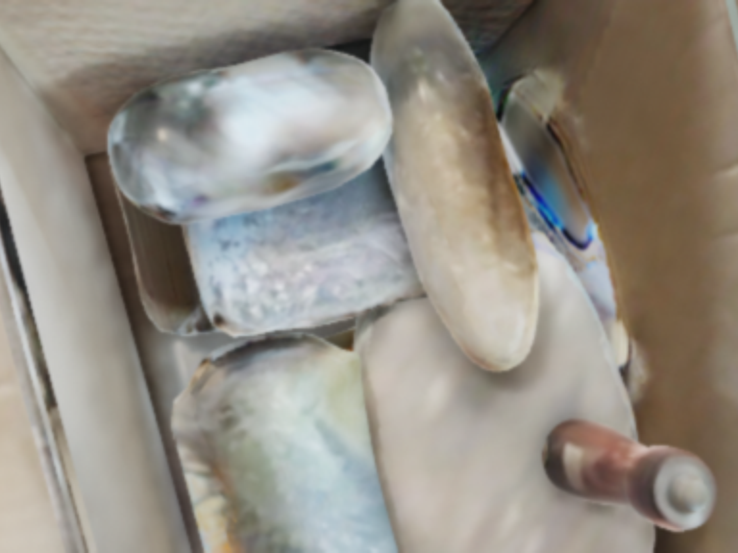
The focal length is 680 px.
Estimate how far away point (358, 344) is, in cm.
46.2
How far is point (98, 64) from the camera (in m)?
0.37
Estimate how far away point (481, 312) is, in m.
0.38
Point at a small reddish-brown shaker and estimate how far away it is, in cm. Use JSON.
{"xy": [575, 457], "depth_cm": 40.3}
